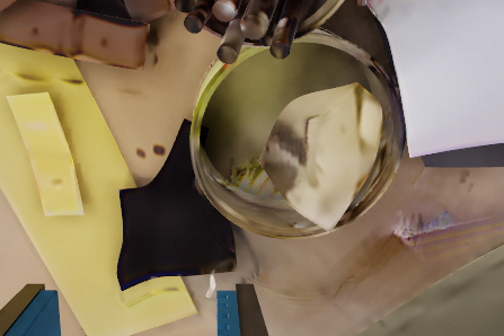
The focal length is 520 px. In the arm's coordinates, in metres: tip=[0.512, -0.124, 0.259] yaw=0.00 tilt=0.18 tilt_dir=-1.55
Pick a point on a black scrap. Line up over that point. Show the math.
Black scrap: at (166, 221)
Spot straight below the gripper: (182, 117)
Offset right in the picture: about -0.010 m
Offset up in the picture: about -0.054 m
Picture right, in the arm's axes = (cos(yaw), sin(yaw)) = (cos(0.00), sin(0.00)) = (1.000, 0.000)
Picture up, in the arm's axes = (-sin(yaw), cos(yaw)) = (0.000, 1.000)
Move = offset right * picture right + offset up * picture up = -0.010 * (1.000, 0.000) + (-0.054) * (0.000, 1.000) = (-0.010, -0.054) m
Goal = tip + move = (0.512, -0.124) + (-0.010, -0.054) = (0.502, -0.178) m
Length of the move = sqrt((-0.010)^2 + (-0.054)^2) = 0.055 m
Lined up before moving (within 0.02 m)? 0.055 >= 0.02, so no
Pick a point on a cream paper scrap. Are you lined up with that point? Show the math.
Cream paper scrap: at (309, 175)
Spot straight below the gripper: (182, 117)
Offset right in the picture: about 0.056 m
Offset up in the picture: about -0.014 m
Picture right, in the arm's axes = (cos(yaw), sin(yaw)) = (cos(0.00), sin(0.00)) = (1.000, 0.000)
Picture up, in the arm's axes = (-sin(yaw), cos(yaw)) = (0.000, 1.000)
Move = offset right * picture right + offset up * picture up = 0.056 * (1.000, 0.000) + (-0.014) * (0.000, 1.000) = (0.056, -0.014) m
Goal = tip + move = (0.512, -0.124) + (0.056, -0.014) = (0.568, -0.138) m
Length of the move = sqrt(0.056^2 + (-0.014)^2) = 0.058 m
Lined up (within 0.02 m)? 0.058 >= 0.02, so no
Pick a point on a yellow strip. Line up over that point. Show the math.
Yellow strip: at (41, 133)
Spot straight below the gripper: (182, 117)
Offset right in the picture: about -0.069 m
Offset up in the picture: about -0.007 m
Picture right, in the arm's axes = (cos(yaw), sin(yaw)) = (cos(0.00), sin(0.00)) = (1.000, 0.000)
Picture up, in the arm's axes = (-sin(yaw), cos(yaw)) = (0.000, 1.000)
Move = offset right * picture right + offset up * picture up = -0.069 * (1.000, 0.000) + (-0.007) * (0.000, 1.000) = (-0.069, -0.007) m
Goal = tip + move = (0.512, -0.124) + (-0.069, -0.007) = (0.443, -0.131) m
Length of the move = sqrt((-0.069)^2 + (-0.007)^2) = 0.069 m
Lined up before moving (within 0.02 m)? 0.069 >= 0.02, so no
